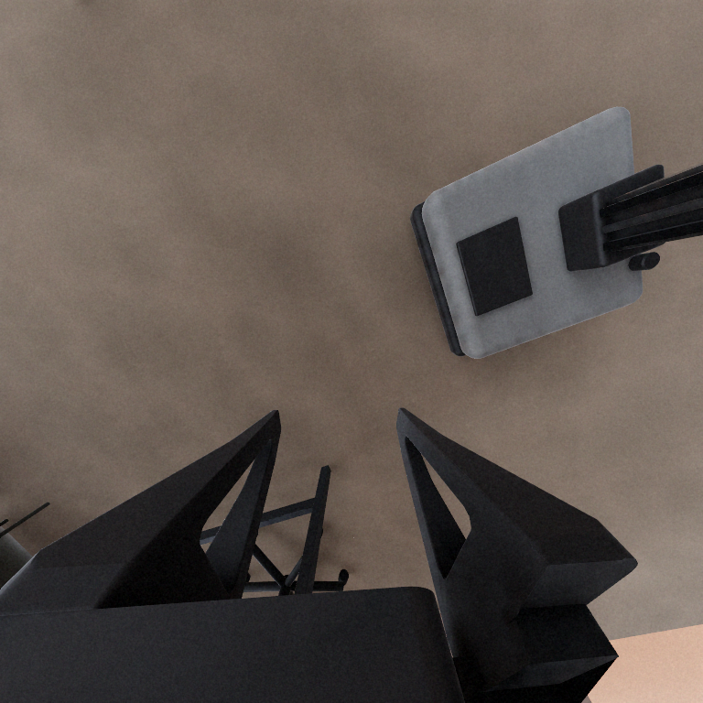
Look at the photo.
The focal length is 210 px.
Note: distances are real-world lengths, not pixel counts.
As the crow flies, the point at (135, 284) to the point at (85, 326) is 11 inches.
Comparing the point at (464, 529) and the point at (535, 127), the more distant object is the point at (464, 529).
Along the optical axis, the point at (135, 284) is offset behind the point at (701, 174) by 18 inches.
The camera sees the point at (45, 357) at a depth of 33 inches.
